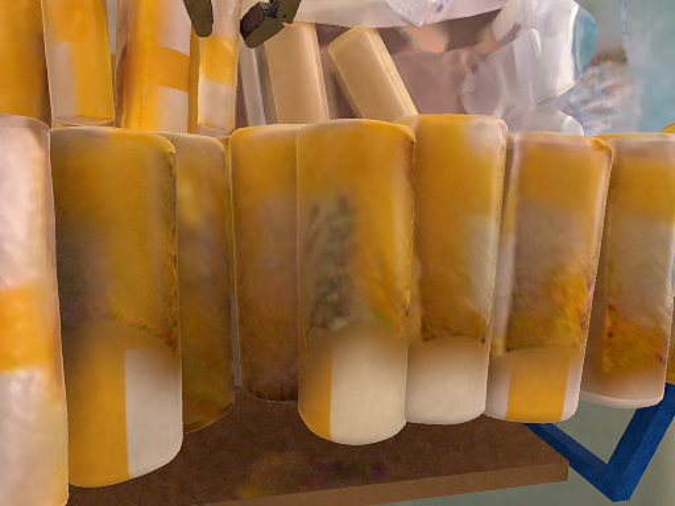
1. Which lies at a shorter distance from the camera: the surface at column 321, row 34 or the surface at column 86, row 283? Answer in a sentence.
Looking at the surface at column 321, row 34 and the surface at column 86, row 283, what sits nearer the lens is the surface at column 86, row 283.
2. Estimate the real-world distance between the surface at column 321, row 34 and the surface at column 294, row 394. Roughly is fine. Answer in a sentence.
A straight line from the surface at column 321, row 34 to the surface at column 294, row 394 would be 23 inches long.
3. In this image, which is closer: the surface at column 570, row 61 or the surface at column 294, row 394? Answer in a sentence.
From the camera's viewpoint, the closer of the surface at column 570, row 61 and the surface at column 294, row 394 is the surface at column 294, row 394.
4. Of the two, the surface at column 16, row 16 and the surface at column 537, row 406, which one is farther back? Answer in a sentence.
Looking at the surface at column 16, row 16 and the surface at column 537, row 406, the one further back is the surface at column 16, row 16.
5. How far is the surface at column 663, row 135 from me, looking through this camera? Roughly is fine. Answer in a sentence.
Seen from the camera, the surface at column 663, row 135 lies at a depth of 17 inches.
6. I want to know how far the surface at column 663, row 135 is from the surface at column 16, row 16. Roughly is fine. Answer in a sentence.
The 3D distance between the surface at column 663, row 135 and the surface at column 16, row 16 comes to 29 inches.
7. I want to know how far the surface at column 86, row 283 is from the surface at column 570, row 61. Roughly is fine. Answer in a sentence.
In the real scene, the surface at column 86, row 283 and the surface at column 570, row 61 are separated by 29 inches, point to point.
